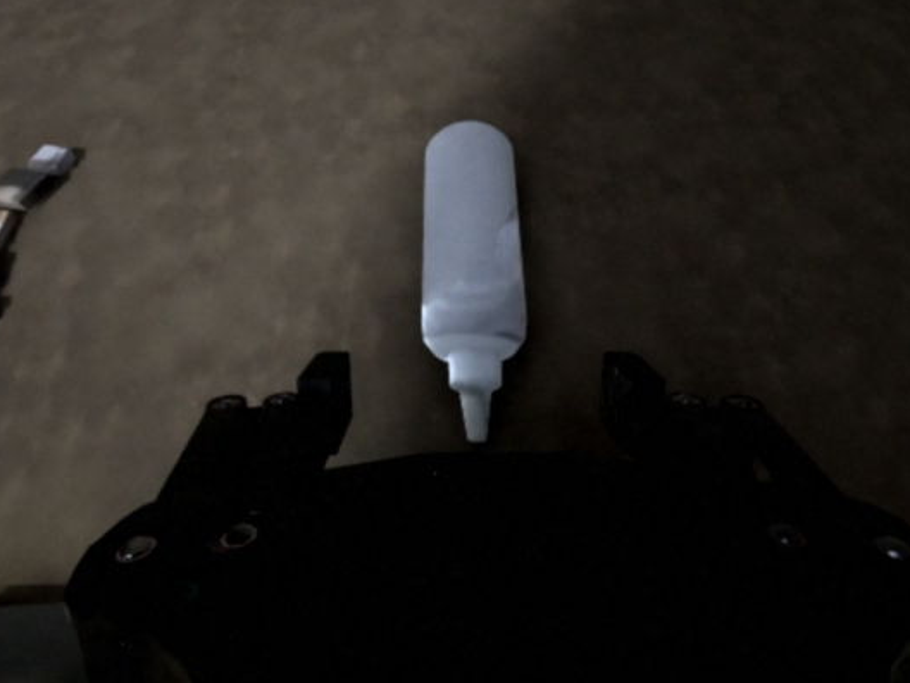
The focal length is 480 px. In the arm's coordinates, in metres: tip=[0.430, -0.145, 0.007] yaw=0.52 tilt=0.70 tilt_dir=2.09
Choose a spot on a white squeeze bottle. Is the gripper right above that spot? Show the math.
White squeeze bottle: pixel (461, 233)
Spot straight below the gripper: (468, 429)
Gap right in the picture ≈ -0.002 m
Gap up in the picture ≈ 0.068 m
Picture right, in the arm's axes = (cos(yaw), sin(yaw)) = (cos(0.52), sin(0.52)) = (0.868, 0.497)
Picture up, in the arm's axes = (-sin(yaw), cos(yaw)) = (-0.497, 0.868)
Move = gap right · picture right + gap up · picture up = -0.002 · (0.868, 0.497) + 0.068 · (-0.497, 0.868) = (-0.036, 0.058) m
Target = tip + move = (0.430, -0.145) + (-0.036, 0.058) = (0.394, -0.087) m
Distance to move = √((-0.036)² + 0.058²) = 0.068 m
Lined up (within 0.02 m)? 0.068 ≥ 0.02, so no
